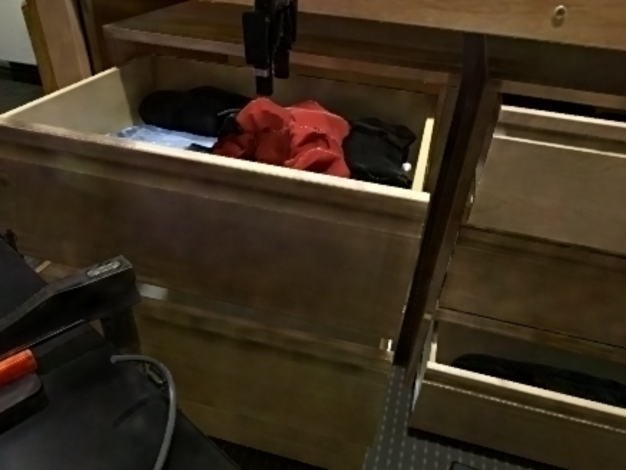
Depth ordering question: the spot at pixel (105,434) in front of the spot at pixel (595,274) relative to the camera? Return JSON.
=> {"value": true}
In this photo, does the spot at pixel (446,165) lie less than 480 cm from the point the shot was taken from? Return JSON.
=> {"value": true}
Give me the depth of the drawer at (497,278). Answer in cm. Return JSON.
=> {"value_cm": 94.3}
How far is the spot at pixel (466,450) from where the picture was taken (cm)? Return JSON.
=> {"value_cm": 103.9}
